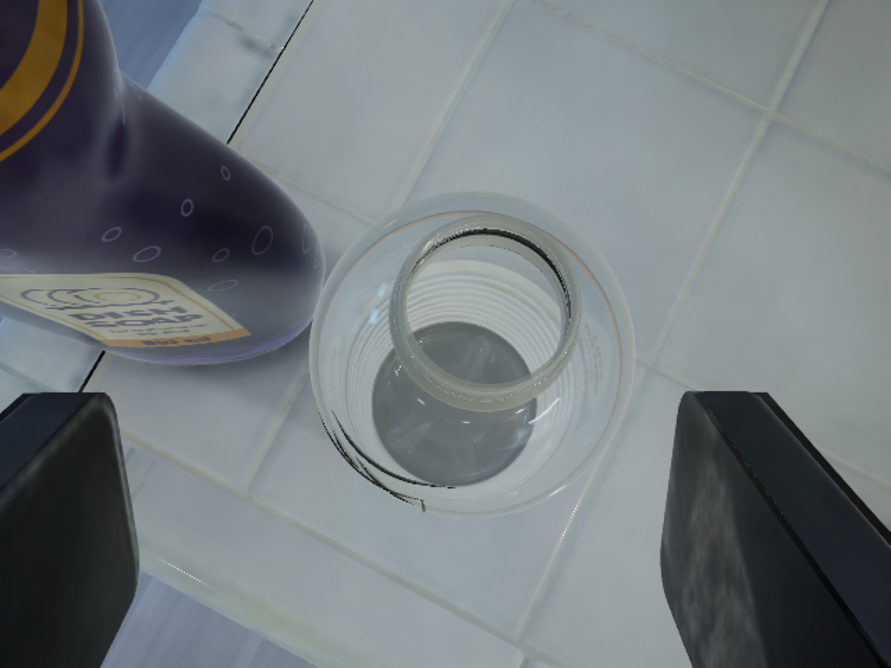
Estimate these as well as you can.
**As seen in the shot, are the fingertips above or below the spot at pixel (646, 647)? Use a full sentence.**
In the shot, the fingertips are above the spot at pixel (646, 647).

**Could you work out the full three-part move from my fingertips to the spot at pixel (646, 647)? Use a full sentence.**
To touch the spot at pixel (646, 647), the robot must shift its gripper 0.075 meters to the right, 0.164 meters down and 0.160 meters forward.

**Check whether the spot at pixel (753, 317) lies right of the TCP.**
yes

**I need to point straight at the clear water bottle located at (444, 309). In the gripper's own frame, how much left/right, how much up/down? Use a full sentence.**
The sideways and vertical offset from the gripper's axis to the clear water bottle located at (444, 309) is 0.004 meters to the right and 0.046 meters down.

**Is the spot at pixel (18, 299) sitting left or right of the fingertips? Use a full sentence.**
Relative to my fingers, the spot at pixel (18, 299) is on my left.

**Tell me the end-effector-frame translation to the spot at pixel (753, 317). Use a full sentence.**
The hand-frame displacement from the fingertips to the spot at pixel (753, 317) is 0.120 meters to the right, 0.062 meters down and 0.220 meters forward.

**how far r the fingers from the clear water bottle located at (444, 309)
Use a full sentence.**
Measured from the fingertips, the clear water bottle located at (444, 309) is 0.190 meters away.

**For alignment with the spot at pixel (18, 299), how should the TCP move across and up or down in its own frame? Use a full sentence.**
The in-plane displacement from the gripper axis to the spot at pixel (18, 299) amounts to 0.099 meters to the left and 0.021 meters down.

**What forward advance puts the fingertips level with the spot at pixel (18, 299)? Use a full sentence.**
The gripper's remaining advance to be level with the spot at pixel (18, 299) is 0.117 meters.

